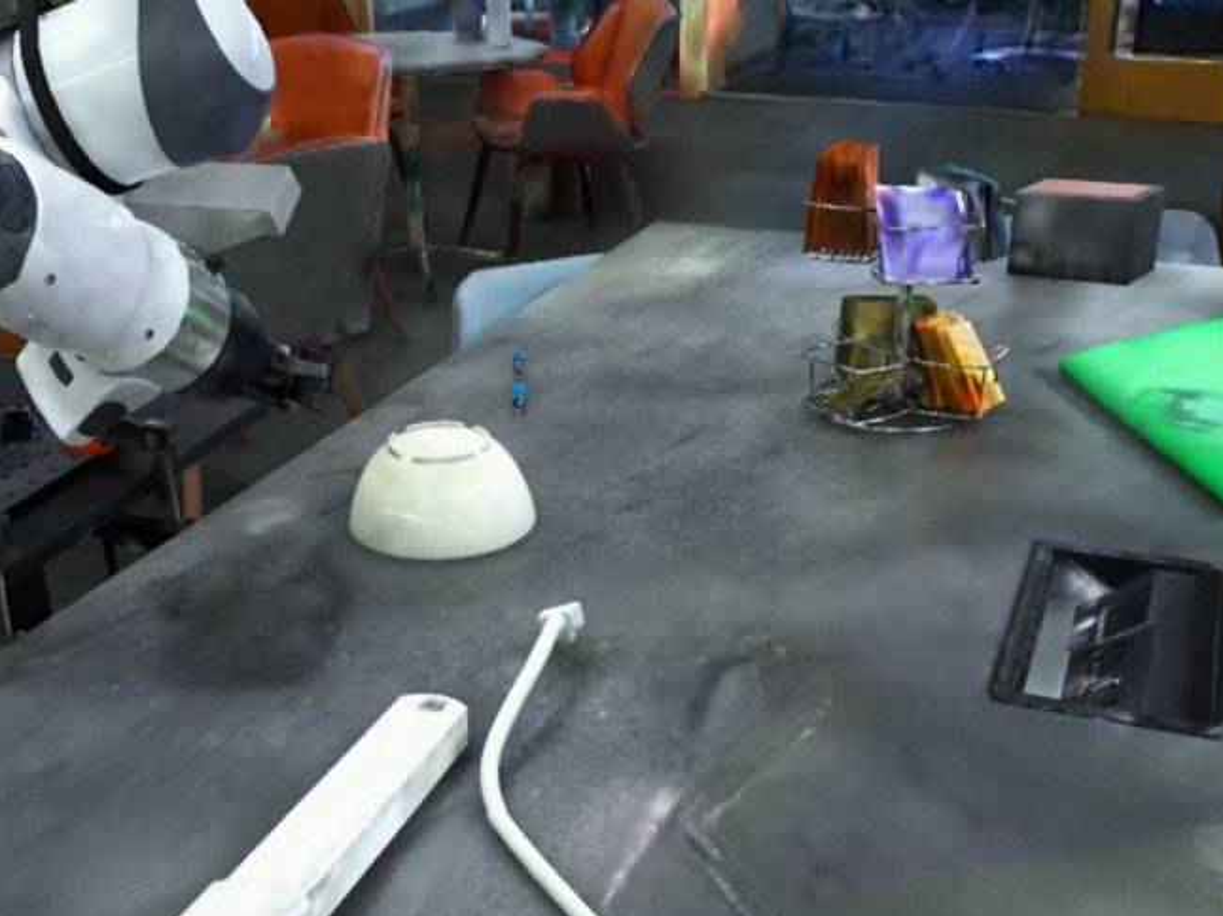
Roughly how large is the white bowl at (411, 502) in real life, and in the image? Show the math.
Physical size ≈ 12.0 cm
Opposite edges: (356, 491), (530, 491)
Size in the image = 530 - 356 = 174 px
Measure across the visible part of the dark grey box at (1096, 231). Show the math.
Physical size ≈ 15.8 cm
Opposite edges: (1011, 223), (1158, 237)
Size in the image = √((1158 - 1011)² + (237 - 223)²) = 148 px
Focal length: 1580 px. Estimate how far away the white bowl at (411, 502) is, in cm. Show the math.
Distance from the camera = focal length × physical size / size in the image = 1580 × 12.0 / 174 = 109.0 cm
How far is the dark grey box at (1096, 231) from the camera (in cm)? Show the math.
Distance from the camera = focal length × physical size / size in the image = 1580 × 15.8 / 148 = 168.7 cm
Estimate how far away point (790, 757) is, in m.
0.837
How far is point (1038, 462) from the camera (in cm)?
120.8
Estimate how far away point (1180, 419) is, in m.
1.224
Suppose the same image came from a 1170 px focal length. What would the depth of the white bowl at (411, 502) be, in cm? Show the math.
Distance from the camera = focal length × physical size / size in the image = 1170 × 12.0 / 174 = 80.7 cm
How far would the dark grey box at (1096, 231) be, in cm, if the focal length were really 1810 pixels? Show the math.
Distance from the camera = focal length × physical size / size in the image = 1810 × 15.8 / 148 = 193.2 cm
